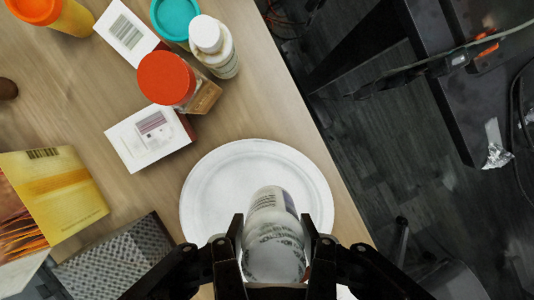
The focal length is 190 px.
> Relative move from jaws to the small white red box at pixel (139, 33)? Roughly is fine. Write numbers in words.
Left by six inches, up by seven inches, forward by three inches
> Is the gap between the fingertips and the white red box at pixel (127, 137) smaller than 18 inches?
Yes
